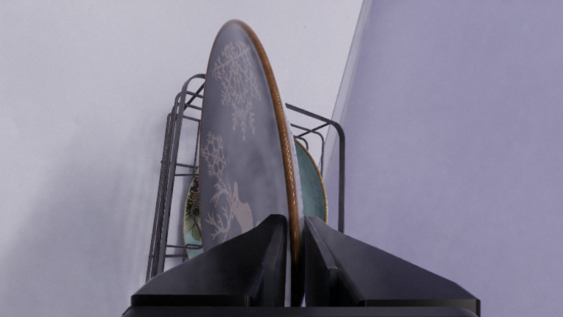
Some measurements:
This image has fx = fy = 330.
Compute the depth of the black wire dish rack seen at column 174, row 117 in camera coordinates. A rough figure will do. -> 0.35 meters
Tell me which of pixel column 217, row 76 and pixel column 217, row 194 sits nearer to the lens. -> pixel column 217, row 76
Are the camera and pixel column 237, row 188 separated by more than 0.1 meters? (Y/N) -> Y
Depth estimate for pixel column 237, row 197, please. A rough figure will do. -> 0.24 meters
What depth does the camera see pixel column 410, row 265 at? A rough figure will do. -> 0.07 meters
